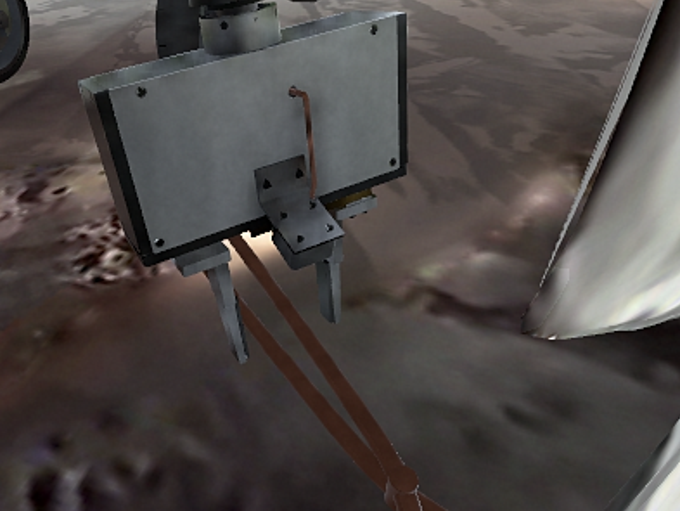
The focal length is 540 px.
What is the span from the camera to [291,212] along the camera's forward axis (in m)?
0.27

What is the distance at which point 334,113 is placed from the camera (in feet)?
0.89

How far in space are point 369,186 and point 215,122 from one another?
0.318 ft

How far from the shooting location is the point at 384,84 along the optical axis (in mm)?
281

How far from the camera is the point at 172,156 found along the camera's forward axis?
0.23 m

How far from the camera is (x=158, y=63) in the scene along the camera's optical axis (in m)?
0.25

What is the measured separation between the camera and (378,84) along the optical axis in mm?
279

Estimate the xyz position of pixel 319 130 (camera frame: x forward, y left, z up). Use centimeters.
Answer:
(27.0, 1.2, 6.1)

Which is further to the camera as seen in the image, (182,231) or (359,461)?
(359,461)

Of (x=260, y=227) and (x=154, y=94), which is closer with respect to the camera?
(x=154, y=94)

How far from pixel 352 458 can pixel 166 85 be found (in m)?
0.21

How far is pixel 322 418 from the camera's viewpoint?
0.31 metres

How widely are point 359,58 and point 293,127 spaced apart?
1.76 inches

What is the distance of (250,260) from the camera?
15.56 inches

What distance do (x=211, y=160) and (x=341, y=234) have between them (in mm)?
70

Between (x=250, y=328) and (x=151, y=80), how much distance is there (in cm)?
18.5

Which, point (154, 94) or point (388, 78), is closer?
point (154, 94)

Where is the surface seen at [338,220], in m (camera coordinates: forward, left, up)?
(0.314, 0.003, 0.020)

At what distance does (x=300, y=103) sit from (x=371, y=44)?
0.144ft

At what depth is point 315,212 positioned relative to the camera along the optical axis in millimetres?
267

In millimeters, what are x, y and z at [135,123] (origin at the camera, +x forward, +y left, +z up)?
(218, 86, 56)

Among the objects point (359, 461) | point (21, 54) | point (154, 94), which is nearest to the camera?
point (154, 94)

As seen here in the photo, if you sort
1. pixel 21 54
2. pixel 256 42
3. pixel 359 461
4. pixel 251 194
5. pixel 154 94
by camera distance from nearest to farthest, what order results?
1. pixel 154 94
2. pixel 256 42
3. pixel 251 194
4. pixel 359 461
5. pixel 21 54
